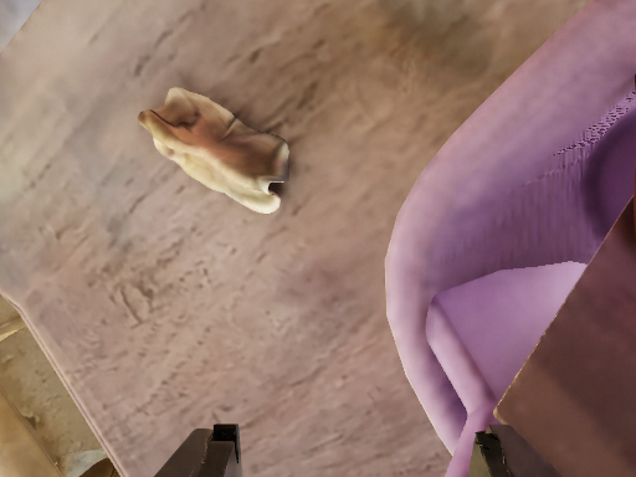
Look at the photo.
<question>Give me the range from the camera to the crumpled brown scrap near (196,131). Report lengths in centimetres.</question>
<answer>~36.9 centimetres</answer>
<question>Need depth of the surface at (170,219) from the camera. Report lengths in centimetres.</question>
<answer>~39.4 centimetres</answer>
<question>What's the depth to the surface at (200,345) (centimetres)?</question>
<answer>~40.2 centimetres</answer>
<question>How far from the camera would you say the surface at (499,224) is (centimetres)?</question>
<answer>~21.6 centimetres</answer>
